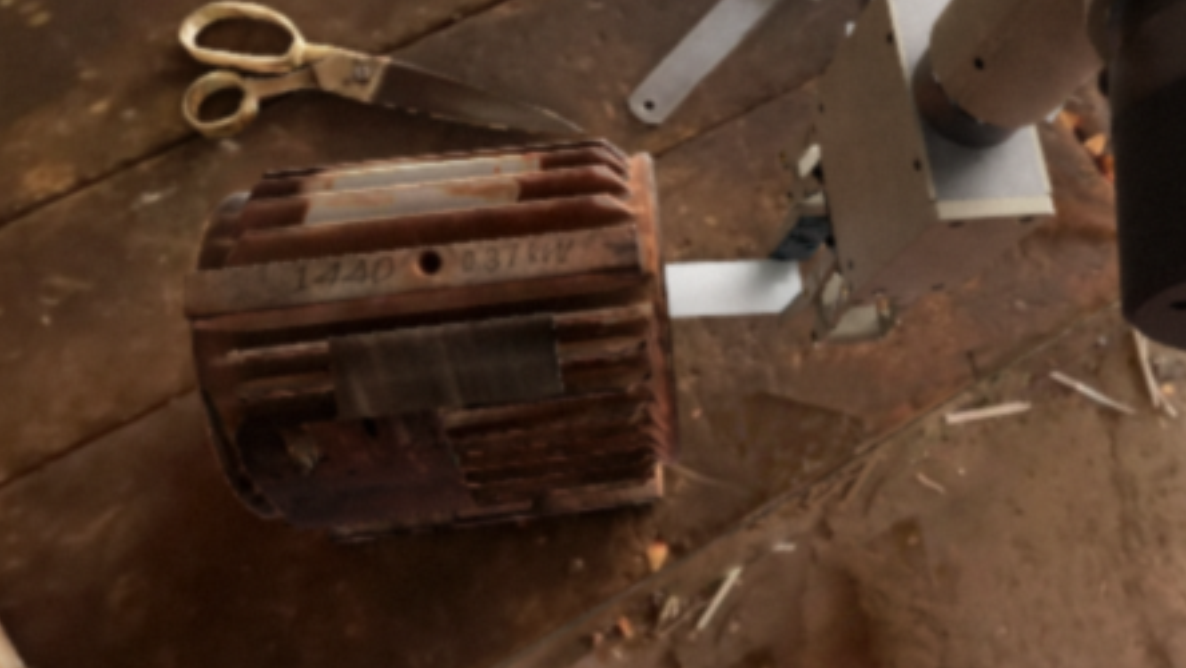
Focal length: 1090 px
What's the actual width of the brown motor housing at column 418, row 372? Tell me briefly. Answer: 6.8 in
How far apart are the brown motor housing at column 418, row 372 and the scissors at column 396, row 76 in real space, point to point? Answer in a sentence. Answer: It's about 9.9 in.
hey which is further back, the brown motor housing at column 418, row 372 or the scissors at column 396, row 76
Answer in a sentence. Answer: The scissors are further away.
